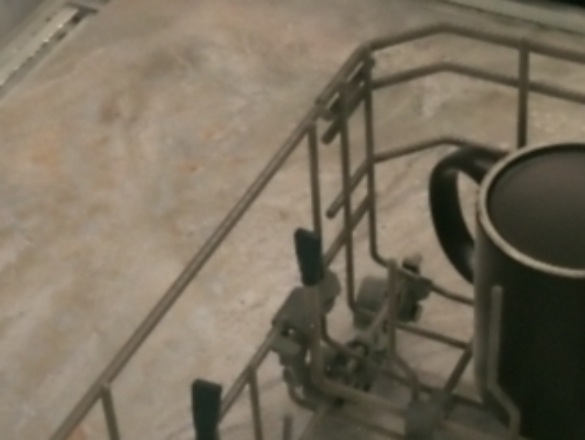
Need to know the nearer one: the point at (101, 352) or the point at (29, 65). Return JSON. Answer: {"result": "point at (101, 352)"}
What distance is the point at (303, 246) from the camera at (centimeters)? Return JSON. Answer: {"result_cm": 60.3}
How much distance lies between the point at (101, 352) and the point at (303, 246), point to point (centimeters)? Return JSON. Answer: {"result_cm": 17.0}
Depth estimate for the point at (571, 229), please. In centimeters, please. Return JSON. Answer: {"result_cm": 59.1}
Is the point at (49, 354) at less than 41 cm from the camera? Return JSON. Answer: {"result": false}
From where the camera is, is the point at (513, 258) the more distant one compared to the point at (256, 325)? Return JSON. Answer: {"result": false}
